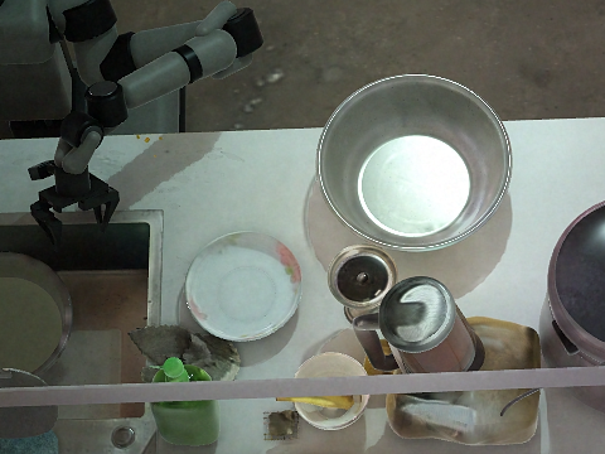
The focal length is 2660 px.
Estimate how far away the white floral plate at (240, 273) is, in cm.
446.3
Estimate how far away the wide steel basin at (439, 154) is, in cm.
446.9
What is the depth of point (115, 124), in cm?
437.1
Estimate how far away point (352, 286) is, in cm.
433.8
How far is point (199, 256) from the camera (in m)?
4.473
